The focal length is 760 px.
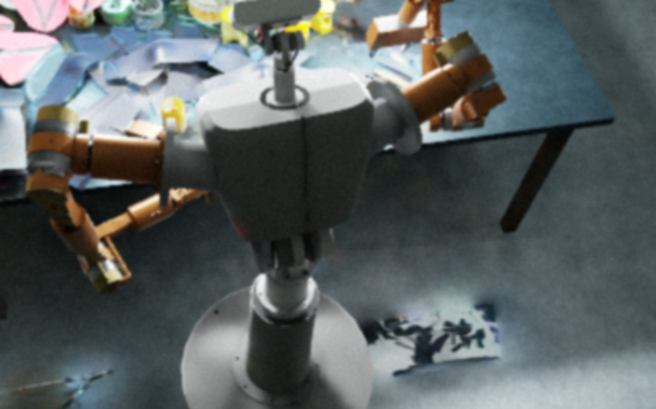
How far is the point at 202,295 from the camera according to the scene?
2617 millimetres

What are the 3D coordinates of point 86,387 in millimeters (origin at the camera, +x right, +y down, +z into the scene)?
(-765, 579, 2395)

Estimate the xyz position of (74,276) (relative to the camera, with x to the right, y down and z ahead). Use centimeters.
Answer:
(-87.2, 24.7, 260.8)

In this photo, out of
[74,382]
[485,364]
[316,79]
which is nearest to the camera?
[316,79]

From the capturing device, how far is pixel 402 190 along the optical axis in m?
2.959

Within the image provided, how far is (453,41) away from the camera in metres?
1.531

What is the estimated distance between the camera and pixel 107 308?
2.554m

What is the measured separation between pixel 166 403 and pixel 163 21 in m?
1.190

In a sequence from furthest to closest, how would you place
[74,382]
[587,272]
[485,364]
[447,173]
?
[447,173]
[587,272]
[485,364]
[74,382]

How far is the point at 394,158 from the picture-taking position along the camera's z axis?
3045 millimetres

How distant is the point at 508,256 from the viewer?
111.69 inches

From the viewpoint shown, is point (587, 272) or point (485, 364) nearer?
point (485, 364)

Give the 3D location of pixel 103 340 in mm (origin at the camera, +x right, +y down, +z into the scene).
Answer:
(-736, 448, 2489)

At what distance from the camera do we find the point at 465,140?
219.0cm

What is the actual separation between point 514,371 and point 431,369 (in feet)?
0.950

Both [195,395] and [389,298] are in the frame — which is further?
[389,298]

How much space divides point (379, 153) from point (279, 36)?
35.01 inches

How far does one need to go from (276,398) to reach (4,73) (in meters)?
1.169

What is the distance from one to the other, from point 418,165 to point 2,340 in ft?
5.401

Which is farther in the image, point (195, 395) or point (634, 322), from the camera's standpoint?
point (634, 322)

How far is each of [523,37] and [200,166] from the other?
145.3 cm

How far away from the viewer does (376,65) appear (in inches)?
90.73

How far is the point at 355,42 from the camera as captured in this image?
2.350 metres
